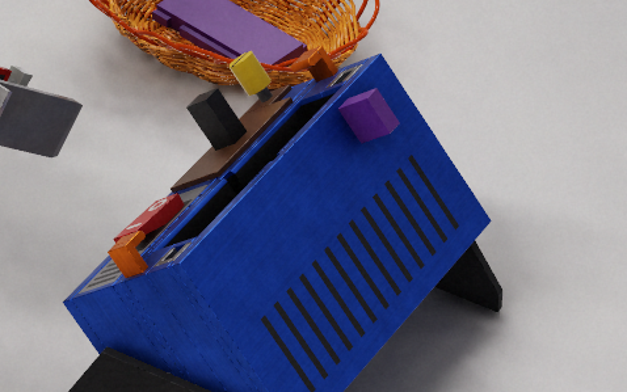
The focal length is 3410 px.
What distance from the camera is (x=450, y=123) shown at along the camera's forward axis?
194.6cm

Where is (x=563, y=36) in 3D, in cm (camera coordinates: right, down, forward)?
(14.7, -9.4, 200.9)

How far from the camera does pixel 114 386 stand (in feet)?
5.59

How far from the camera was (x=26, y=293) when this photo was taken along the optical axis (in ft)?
6.01

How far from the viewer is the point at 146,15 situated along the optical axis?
6.593 ft

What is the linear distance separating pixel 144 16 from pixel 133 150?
117 millimetres

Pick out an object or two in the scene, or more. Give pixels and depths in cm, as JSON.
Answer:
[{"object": "brown panel", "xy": [211, 119], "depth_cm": 175.6}, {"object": "orange basket", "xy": [190, 57], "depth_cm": 194.1}]

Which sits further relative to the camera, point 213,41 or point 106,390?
point 213,41

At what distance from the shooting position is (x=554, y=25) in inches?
79.39

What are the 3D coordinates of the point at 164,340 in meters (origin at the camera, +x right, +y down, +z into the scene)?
(-0.073, 0.071, 1.671)

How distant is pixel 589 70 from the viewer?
1.99m

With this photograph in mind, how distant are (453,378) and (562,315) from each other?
0.08 meters

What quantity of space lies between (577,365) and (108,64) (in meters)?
0.36

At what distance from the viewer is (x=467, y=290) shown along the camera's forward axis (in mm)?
1824

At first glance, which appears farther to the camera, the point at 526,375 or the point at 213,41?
the point at 213,41

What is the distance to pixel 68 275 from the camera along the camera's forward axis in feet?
6.05

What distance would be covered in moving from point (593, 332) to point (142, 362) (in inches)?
10.44
